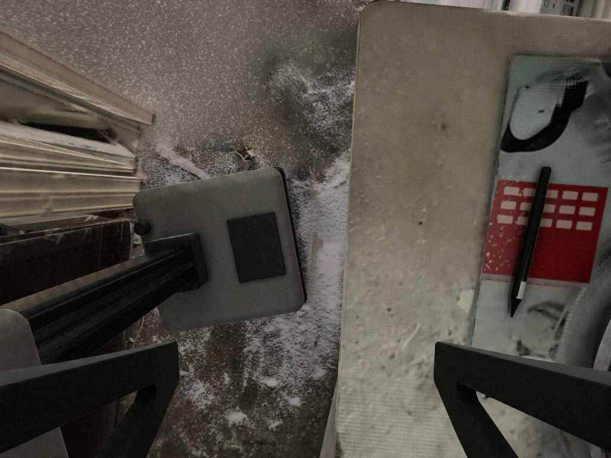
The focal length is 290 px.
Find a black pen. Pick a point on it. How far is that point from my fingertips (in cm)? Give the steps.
Where the fingertips would meet: pixel (306, 359), depth ~ 9.9 cm
Black pen: pixel (525, 262), depth ~ 24.2 cm
Ahead = object depth - fingertip depth = 24.2 - 9.9 = 14.3 cm
Right of the fingertips ~ 18.5 cm
Down from the fingertips ~ -1.7 cm
Straight-line distance = sqrt(ahead**2 + right**2 + down**2) = sqrt(14.3**2 + 18.5**2 + (-1.7)**2) = 23.4 cm
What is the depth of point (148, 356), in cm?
8.0
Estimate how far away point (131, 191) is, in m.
1.017
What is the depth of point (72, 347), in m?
0.401
